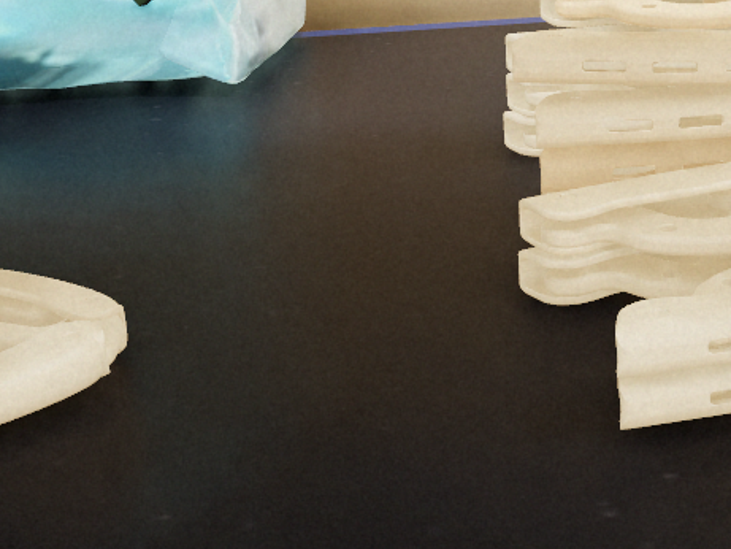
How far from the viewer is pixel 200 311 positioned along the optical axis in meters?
0.35

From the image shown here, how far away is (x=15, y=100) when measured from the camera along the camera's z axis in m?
0.50

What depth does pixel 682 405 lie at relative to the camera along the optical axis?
28.9 cm

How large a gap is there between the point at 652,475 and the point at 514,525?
0.087 feet

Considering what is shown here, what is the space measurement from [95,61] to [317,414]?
0.21 meters

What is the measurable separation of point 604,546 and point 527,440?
1.42 inches

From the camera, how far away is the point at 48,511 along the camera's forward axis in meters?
0.28

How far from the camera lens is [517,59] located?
0.37 m

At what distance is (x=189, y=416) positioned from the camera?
31.1 cm

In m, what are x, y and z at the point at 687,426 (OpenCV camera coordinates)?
(0.055, 0.026, 0.293)

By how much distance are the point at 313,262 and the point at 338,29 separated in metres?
0.21

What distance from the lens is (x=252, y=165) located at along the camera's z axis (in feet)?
1.43

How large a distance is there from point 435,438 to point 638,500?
0.04 metres

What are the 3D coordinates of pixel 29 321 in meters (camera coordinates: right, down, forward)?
(-0.065, 0.009, 0.339)

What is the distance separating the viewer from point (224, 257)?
38.0 centimetres

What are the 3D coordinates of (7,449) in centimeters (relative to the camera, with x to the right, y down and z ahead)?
(-6.2, 3.0, 30.5)

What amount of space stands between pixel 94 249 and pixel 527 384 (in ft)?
0.40

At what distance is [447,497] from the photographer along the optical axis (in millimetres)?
278
